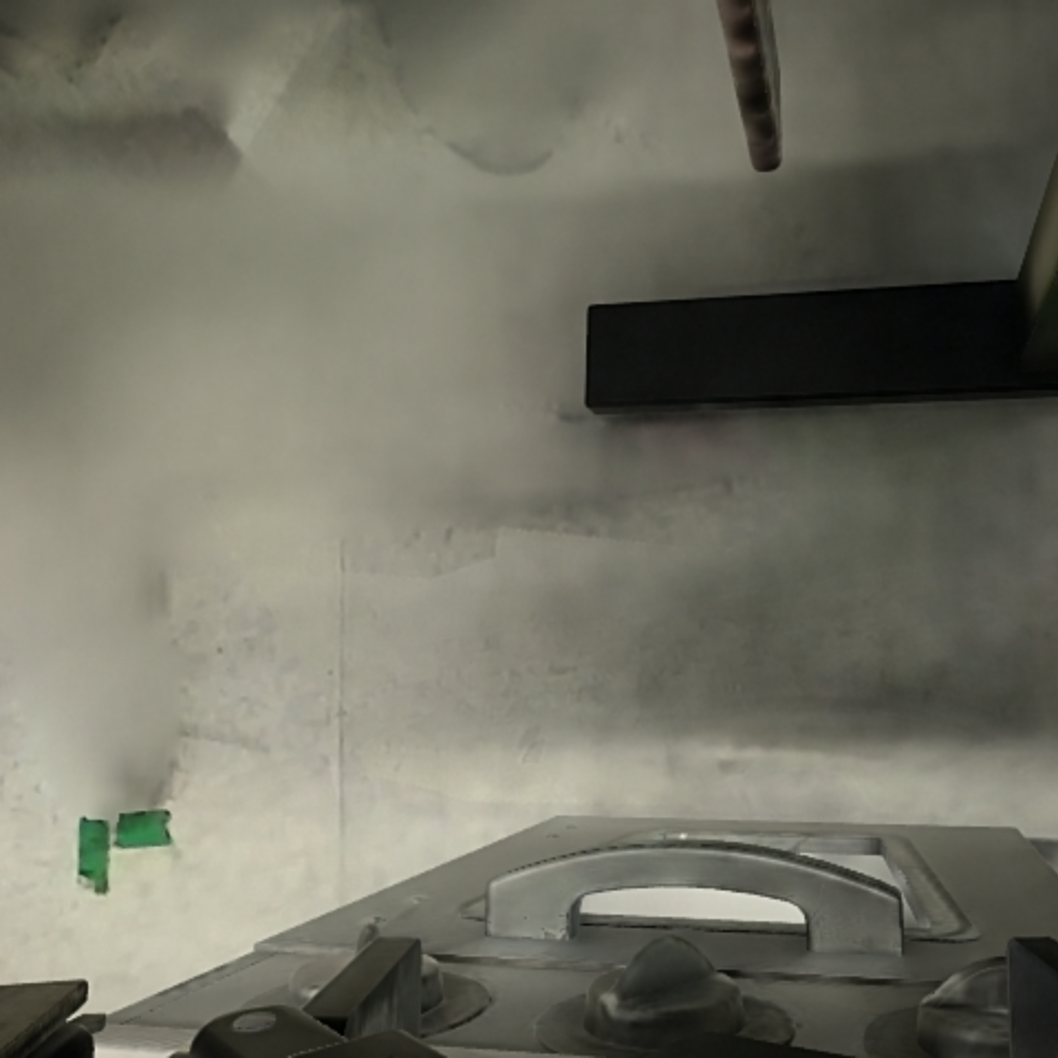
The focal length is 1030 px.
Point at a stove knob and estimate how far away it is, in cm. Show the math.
Position in the image: (644, 1010)
Edges: (584, 1005), (733, 979)
Span in pixels = √((733 - 584)² + (1005 - 979)²) = 151 px
Physical span ≈ 3.6 cm
Distance = focal length × physical span / span in pixels = 1030 × 3.6 / 151 = 24.6 cm
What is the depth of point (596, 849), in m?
0.313
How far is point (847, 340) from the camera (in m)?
0.624
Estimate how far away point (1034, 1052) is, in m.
0.140
